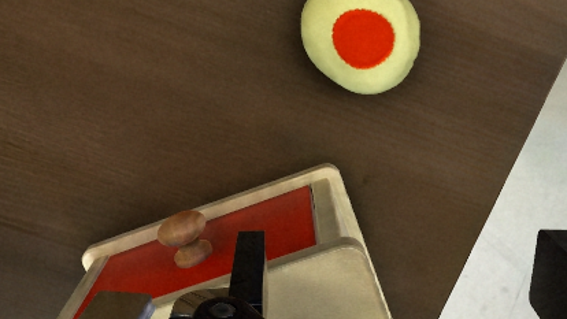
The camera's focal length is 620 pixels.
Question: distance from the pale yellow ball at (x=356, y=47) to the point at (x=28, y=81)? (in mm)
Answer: My estimate is 166 millimeters.

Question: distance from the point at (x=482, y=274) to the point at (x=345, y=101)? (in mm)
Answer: My estimate is 920 millimeters.

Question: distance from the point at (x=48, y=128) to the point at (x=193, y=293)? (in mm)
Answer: My estimate is 219 millimeters.

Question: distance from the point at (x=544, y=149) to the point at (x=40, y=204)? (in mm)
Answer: My estimate is 938 millimeters.

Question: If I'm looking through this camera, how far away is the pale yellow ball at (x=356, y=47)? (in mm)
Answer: 274 millimeters.

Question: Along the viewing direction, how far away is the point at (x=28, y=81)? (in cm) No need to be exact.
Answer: The camera is 31 centimeters from the point at (x=28, y=81).

